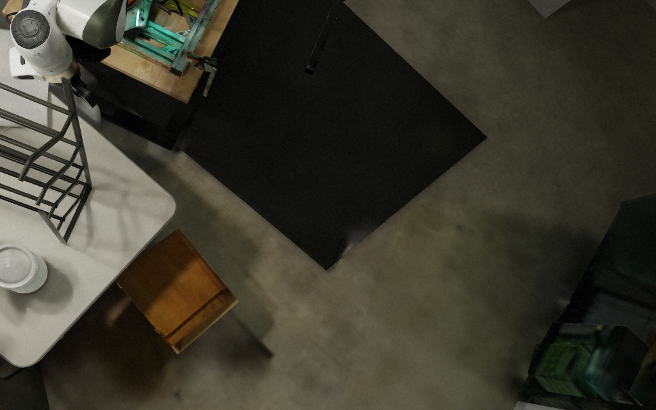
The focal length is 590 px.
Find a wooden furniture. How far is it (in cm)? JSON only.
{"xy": [188, 290], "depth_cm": 202.3}
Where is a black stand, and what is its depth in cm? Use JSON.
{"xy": [66, 86], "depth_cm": 94.7}
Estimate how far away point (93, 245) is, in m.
1.65
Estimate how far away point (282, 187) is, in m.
2.76
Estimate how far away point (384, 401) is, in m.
2.74
